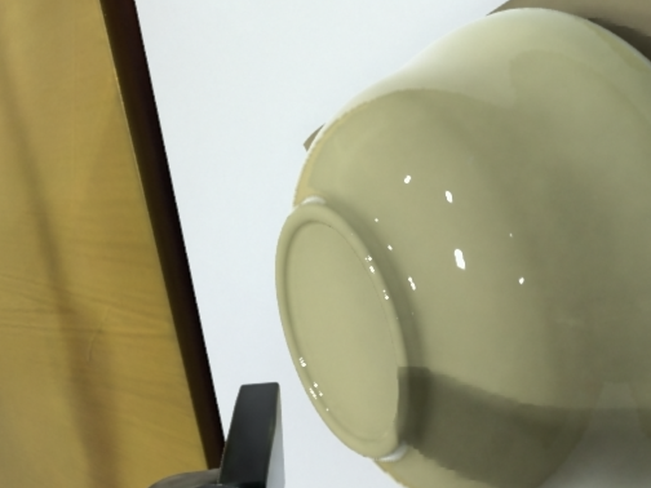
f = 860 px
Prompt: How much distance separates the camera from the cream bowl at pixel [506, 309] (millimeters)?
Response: 160mm.

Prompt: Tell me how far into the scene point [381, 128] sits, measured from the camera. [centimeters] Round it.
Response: 18cm.

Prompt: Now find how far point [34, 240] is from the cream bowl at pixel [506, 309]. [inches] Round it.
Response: 21in.

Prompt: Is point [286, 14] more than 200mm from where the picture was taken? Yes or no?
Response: Yes.

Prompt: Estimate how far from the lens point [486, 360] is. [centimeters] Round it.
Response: 16cm.

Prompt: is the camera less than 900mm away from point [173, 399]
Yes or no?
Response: Yes.

